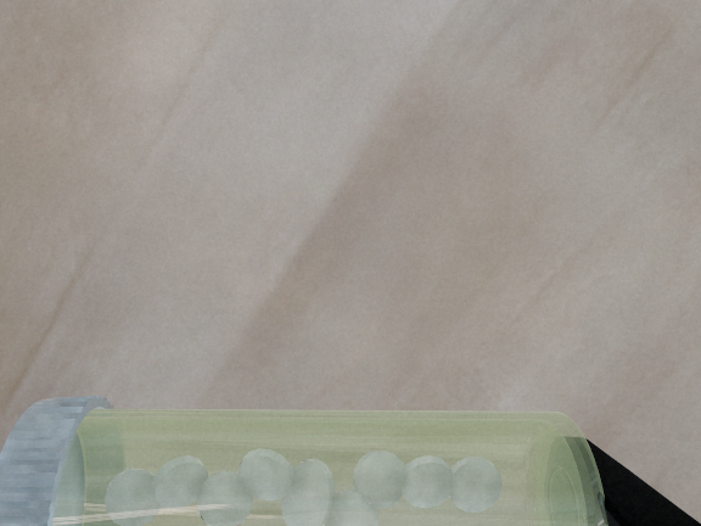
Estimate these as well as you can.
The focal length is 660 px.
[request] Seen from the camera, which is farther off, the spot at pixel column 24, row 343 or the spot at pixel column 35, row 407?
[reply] I think the spot at pixel column 24, row 343.
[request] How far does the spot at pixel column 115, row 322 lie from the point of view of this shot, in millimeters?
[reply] 186 millimetres.
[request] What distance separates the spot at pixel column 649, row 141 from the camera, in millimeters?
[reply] 165 millimetres.
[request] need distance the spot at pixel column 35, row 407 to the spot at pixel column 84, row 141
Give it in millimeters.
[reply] Straight line: 119 millimetres.
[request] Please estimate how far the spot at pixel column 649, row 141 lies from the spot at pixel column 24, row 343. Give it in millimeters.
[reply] They're about 179 millimetres apart.
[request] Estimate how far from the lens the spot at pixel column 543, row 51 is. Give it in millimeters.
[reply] Somewhere near 163 millimetres.
